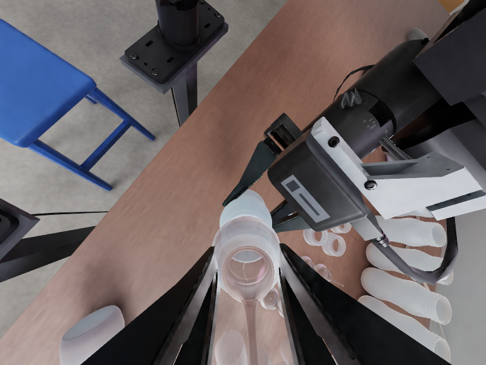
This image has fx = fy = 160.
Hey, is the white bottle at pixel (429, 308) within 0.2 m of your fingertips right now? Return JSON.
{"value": false}
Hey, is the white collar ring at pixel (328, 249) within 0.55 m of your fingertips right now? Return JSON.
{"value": true}
